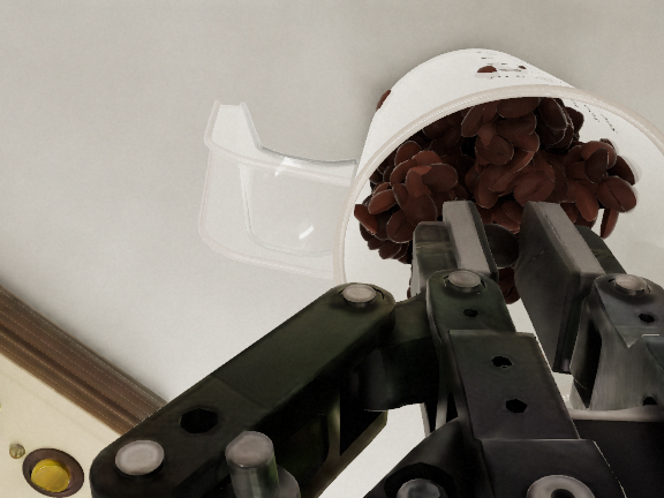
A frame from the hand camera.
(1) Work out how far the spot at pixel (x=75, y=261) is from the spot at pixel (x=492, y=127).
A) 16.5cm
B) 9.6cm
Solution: A
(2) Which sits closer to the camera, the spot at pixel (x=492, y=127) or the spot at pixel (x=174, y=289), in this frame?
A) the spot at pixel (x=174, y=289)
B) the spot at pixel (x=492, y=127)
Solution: B
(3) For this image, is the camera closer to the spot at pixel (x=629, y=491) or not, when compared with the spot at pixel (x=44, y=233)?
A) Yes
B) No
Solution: A
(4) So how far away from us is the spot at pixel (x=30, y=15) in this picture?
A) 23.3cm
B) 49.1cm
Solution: A
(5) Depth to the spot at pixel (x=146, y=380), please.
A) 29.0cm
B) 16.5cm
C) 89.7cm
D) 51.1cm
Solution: A
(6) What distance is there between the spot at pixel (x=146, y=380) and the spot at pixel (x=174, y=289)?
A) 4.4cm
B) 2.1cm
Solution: A
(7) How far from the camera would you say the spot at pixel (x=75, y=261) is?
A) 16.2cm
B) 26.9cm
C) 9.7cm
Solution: B
